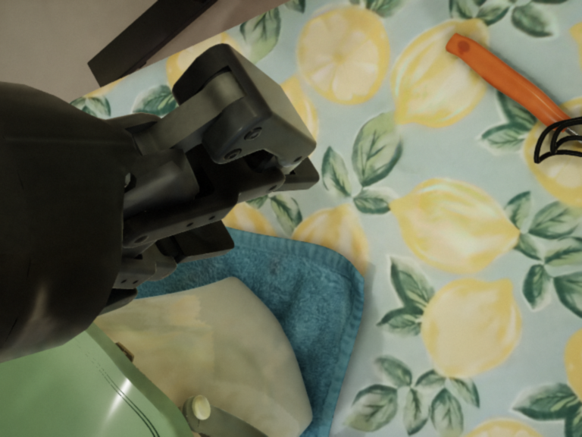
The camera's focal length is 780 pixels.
what is distance of the kitchen utensil at (487, 62) to the camera
Report lengths in cm. Return JSON.
Answer: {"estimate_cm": 55.6}
Is the spot at pixel (394, 214) out past 90 centimeters from the camera? Return JSON.
Answer: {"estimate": false}
Which of these two is further from the camera: the spot at pixel (25, 56), the spot at pixel (336, 315)? Return JSON.
Answer: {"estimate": "spot at pixel (25, 56)"}
Straight-line distance, the spot at pixel (336, 315) to the kitchen utensil at (487, 62) (cm)? Return JSON.
Answer: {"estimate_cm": 22.7}
